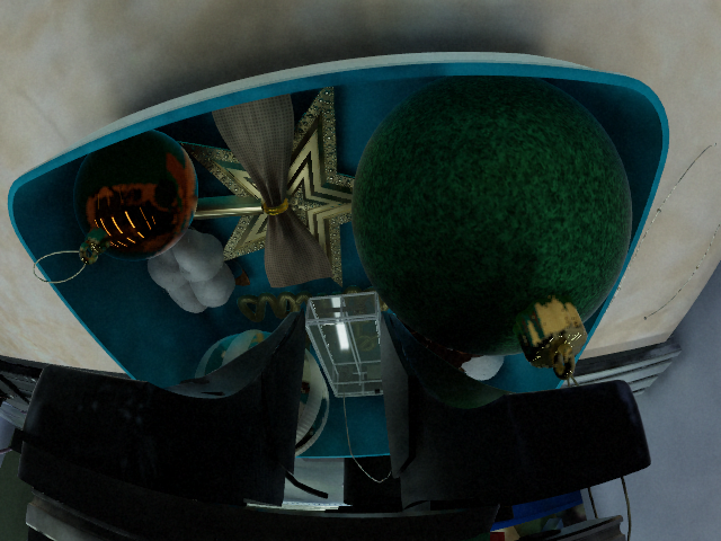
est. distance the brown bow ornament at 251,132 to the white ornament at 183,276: 7 centimeters
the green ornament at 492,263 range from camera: 6 centimeters
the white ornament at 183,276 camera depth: 14 centimeters
